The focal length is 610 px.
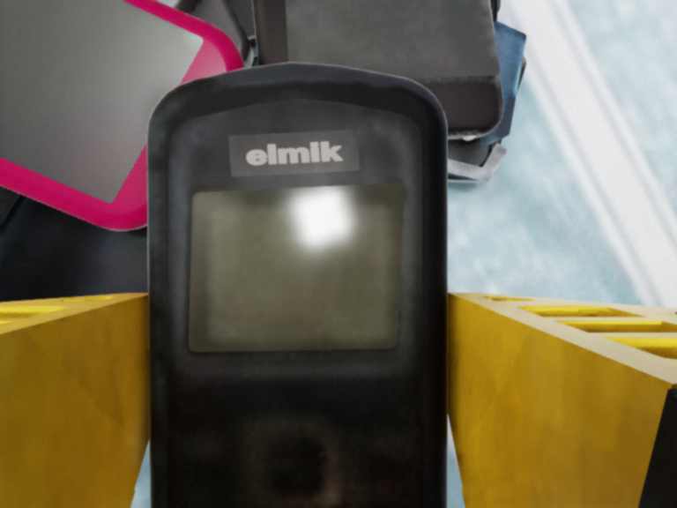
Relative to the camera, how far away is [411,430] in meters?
0.089

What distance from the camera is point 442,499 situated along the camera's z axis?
0.091 metres

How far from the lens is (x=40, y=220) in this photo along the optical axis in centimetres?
15.5

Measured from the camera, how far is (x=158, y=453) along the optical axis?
0.292 ft

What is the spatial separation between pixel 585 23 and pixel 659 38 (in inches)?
0.93

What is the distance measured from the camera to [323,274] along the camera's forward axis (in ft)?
0.291

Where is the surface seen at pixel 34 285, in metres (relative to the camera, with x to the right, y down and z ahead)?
(-0.078, 0.008, 0.156)

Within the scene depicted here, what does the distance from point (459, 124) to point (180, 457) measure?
108mm

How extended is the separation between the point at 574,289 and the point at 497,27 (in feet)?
0.272

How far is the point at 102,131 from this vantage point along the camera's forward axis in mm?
133

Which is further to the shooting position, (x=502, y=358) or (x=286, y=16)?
(x=286, y=16)

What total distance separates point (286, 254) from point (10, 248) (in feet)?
0.331

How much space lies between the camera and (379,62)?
15.8 cm

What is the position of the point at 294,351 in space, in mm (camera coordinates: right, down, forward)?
(-6, 14, 89)

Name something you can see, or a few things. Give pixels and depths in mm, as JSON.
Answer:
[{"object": "black keypad phone", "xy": [286, 286], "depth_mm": 89}]

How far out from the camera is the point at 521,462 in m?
0.062

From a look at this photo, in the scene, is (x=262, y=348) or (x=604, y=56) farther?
(x=604, y=56)

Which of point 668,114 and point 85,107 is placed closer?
point 85,107
